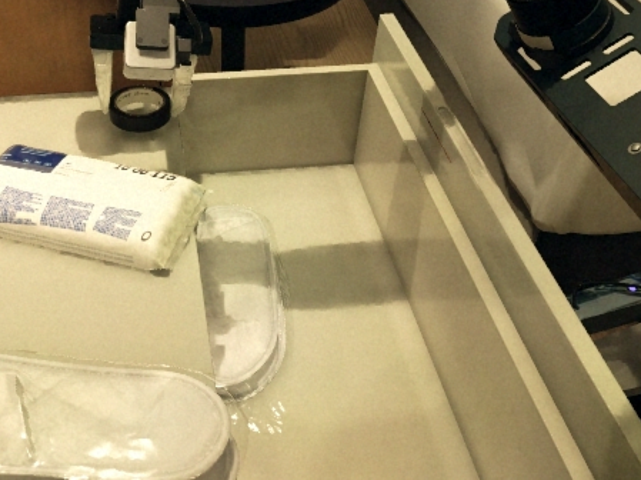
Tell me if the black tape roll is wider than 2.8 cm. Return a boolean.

true

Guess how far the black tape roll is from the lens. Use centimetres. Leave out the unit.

82.7

